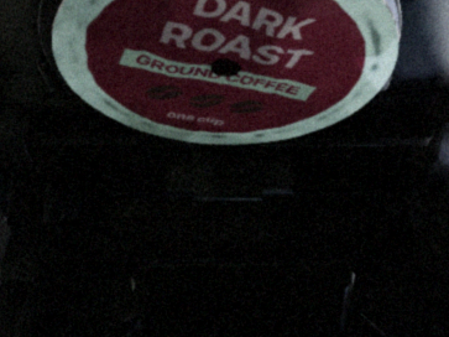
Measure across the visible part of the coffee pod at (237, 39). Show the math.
True span ≈ 4.8 cm
Opposite edges: (51, 39), (397, 39)
Span in the image = 397 - 51 = 346 px
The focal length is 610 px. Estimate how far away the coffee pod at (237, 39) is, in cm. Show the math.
Distance = focal length · true span / span in the image = 610 · 4.8 / 346 = 8.5 cm
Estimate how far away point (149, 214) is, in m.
0.149
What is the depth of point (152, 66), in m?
0.091
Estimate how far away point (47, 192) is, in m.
0.140
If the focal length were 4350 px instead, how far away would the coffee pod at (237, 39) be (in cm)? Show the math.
Distance = focal length · true span / span in the image = 4350 · 4.8 / 346 = 60.3 cm
